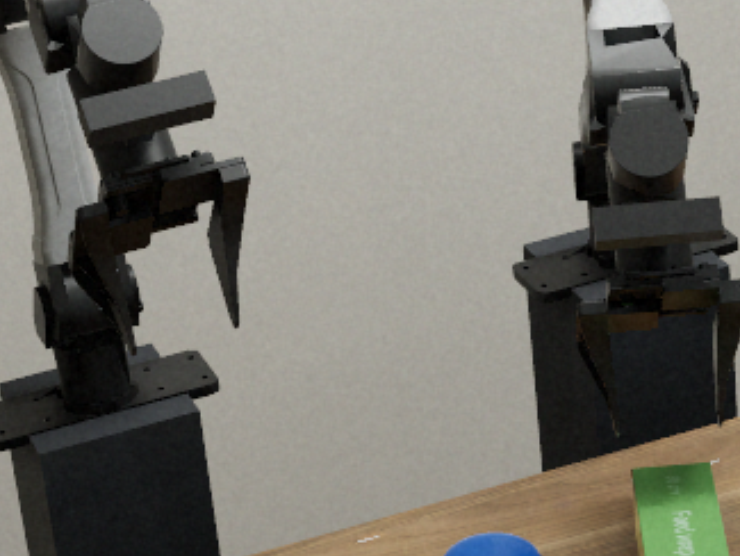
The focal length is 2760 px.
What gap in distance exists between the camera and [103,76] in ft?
6.30

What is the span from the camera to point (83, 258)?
196.1cm

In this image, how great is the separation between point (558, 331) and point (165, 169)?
682 mm

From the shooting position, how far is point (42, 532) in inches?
93.34

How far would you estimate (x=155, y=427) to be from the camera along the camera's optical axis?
91.07 inches

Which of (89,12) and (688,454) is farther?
(688,454)

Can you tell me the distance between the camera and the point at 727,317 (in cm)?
199.5

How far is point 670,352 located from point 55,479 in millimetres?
568

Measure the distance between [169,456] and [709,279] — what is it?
55.6 centimetres

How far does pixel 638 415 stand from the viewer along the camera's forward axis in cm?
249.1

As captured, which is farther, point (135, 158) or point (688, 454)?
point (688, 454)

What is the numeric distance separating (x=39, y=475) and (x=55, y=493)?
0.067ft

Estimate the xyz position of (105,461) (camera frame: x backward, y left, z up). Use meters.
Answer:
(-2.309, 0.220, -0.153)

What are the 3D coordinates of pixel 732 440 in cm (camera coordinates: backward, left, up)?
(-218.6, -28.6, -12.9)

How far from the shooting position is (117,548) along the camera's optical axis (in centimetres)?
234.5

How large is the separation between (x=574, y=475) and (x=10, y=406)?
50.7 centimetres

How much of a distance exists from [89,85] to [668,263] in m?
0.44

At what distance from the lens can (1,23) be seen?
7.293 ft

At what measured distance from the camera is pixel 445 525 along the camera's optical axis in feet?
6.95

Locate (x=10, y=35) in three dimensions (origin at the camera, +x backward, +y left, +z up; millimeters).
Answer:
(-2229, 291, 196)

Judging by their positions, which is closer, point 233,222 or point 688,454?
point 233,222
